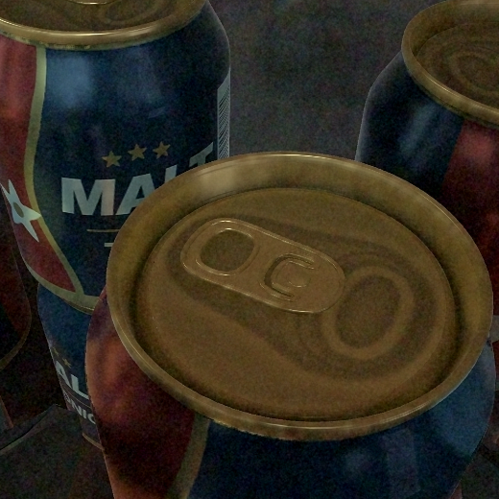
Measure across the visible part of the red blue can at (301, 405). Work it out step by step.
True size ≈ 5.6 cm
Endpoints: (93, 413), (493, 399)
Size in the image = sqrt((493 - 93)^2 + (413 - 399)^2) = 400 px
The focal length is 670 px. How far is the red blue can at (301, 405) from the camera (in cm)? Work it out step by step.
Distance = focal length * true size / size in the image = 670 * 5.6 / 400 = 9.4 cm
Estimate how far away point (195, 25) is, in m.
0.153
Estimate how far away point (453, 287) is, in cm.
10.2
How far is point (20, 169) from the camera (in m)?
0.161
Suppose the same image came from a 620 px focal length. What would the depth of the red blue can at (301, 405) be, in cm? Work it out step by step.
Distance = focal length * true size / size in the image = 620 * 5.6 / 400 = 8.7 cm
